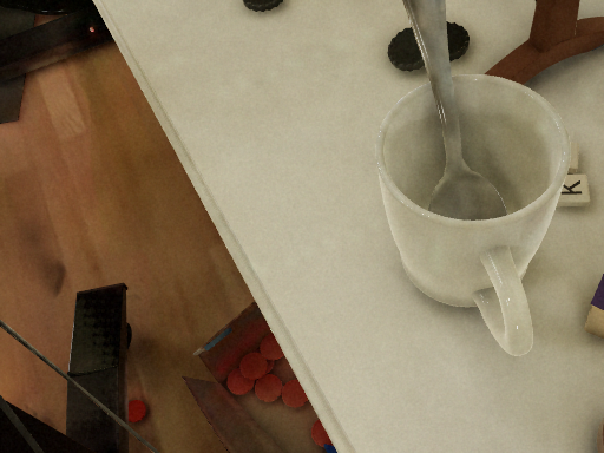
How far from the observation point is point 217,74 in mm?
486

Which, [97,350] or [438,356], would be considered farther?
[97,350]

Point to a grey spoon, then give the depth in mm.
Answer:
[468,204], 360 mm

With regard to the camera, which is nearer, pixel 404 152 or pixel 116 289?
pixel 404 152

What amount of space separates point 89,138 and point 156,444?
60.3cm

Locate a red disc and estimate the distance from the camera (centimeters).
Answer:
(270, 388), 82.0 centimeters

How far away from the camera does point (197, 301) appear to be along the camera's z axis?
3.621ft

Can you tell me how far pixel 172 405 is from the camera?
1.022 meters

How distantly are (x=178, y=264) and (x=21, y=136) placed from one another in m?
0.458

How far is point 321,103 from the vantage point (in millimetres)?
458

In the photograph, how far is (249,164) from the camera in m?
0.441

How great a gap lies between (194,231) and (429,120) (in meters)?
0.867

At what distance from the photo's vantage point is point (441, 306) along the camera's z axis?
0.373m

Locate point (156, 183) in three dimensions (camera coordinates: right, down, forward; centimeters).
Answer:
(-25.6, -7.6, 123.7)

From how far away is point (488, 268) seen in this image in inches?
11.69

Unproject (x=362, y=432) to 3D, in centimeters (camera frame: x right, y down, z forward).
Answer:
(3.0, 10.1, 34.5)

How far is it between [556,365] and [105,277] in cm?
92.1

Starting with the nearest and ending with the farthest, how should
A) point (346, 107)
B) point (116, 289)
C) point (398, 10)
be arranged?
point (346, 107) → point (398, 10) → point (116, 289)

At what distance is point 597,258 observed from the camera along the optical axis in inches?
14.68
